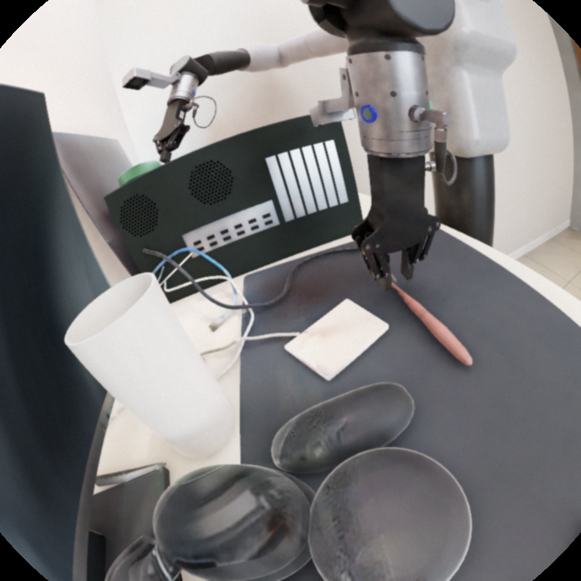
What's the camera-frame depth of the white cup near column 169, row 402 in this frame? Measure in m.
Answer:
0.143
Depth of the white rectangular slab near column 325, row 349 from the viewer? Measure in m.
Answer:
0.236
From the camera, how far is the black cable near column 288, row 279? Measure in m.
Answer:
0.367
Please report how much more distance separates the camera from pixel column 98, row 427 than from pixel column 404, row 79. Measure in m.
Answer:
0.034
